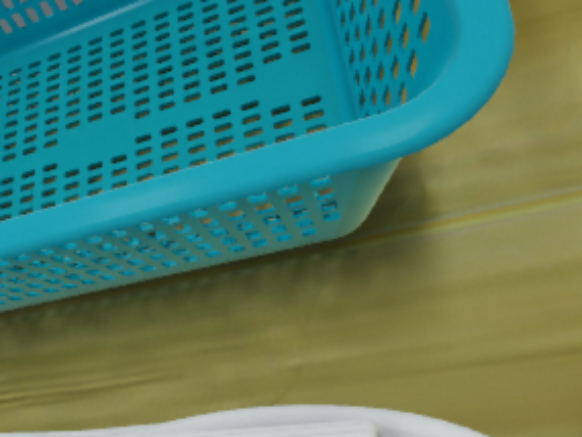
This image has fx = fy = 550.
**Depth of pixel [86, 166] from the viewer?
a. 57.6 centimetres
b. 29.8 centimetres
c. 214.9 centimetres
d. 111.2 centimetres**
b.

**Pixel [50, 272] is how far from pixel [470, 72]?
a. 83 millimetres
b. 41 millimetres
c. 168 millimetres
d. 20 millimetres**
c.

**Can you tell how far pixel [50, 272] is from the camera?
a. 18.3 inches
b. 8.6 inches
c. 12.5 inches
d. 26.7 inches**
b.

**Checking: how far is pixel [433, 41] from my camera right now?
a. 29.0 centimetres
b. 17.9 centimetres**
b.

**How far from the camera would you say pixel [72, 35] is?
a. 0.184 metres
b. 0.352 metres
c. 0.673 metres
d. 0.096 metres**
b.

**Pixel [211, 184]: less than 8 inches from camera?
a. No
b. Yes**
b.

